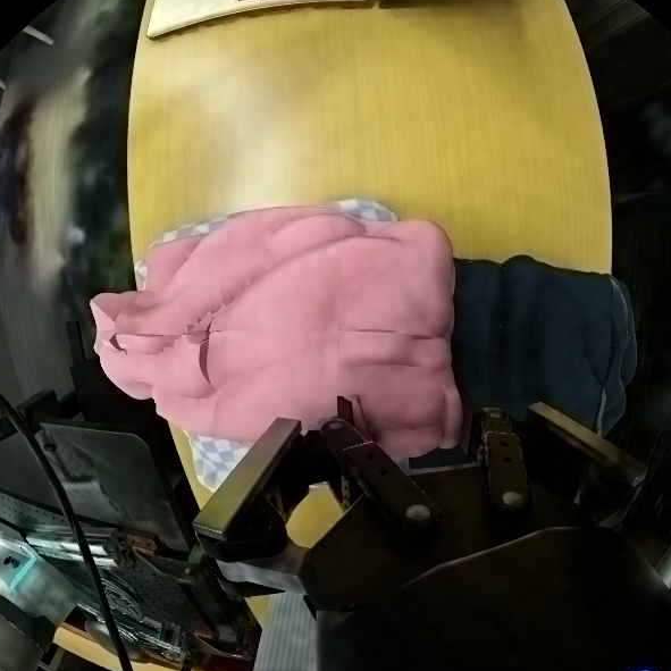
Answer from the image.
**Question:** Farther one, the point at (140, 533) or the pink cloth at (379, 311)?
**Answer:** The point at (140, 533) lies farther out.

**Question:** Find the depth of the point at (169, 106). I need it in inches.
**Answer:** About 8.5 inches from the camera.

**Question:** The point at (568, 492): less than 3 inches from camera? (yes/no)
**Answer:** No.

